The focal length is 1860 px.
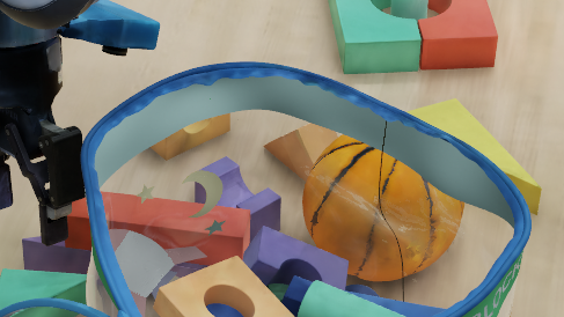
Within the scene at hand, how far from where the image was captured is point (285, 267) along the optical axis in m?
1.443

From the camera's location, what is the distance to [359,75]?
6.018 feet

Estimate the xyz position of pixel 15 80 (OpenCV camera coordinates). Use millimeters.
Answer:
(-201, -59, 1407)

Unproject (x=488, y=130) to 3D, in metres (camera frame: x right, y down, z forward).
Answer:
(0.196, -0.027, 1.771)

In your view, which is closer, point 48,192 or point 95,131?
point 95,131

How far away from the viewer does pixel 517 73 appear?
1845mm

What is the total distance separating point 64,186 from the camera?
1.419m

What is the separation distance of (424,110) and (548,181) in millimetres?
132

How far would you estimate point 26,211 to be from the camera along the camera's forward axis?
65.34 inches

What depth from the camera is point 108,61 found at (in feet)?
6.040

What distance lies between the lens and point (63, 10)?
4.135 ft

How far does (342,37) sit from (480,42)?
0.443ft

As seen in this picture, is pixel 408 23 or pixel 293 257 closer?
pixel 293 257

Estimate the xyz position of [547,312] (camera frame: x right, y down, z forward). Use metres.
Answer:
(0.224, 0.131, 1.574)

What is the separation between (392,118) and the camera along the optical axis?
129.5 centimetres

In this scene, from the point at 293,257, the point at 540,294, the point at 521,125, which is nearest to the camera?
the point at 293,257

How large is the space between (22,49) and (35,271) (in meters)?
0.226

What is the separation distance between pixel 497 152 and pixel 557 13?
29.1 cm

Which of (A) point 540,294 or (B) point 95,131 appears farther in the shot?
(A) point 540,294

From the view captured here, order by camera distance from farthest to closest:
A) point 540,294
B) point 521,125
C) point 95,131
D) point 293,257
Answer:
point 521,125
point 540,294
point 293,257
point 95,131

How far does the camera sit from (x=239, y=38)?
6.163 ft

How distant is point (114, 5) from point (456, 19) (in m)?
0.485

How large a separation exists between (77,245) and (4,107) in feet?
0.617
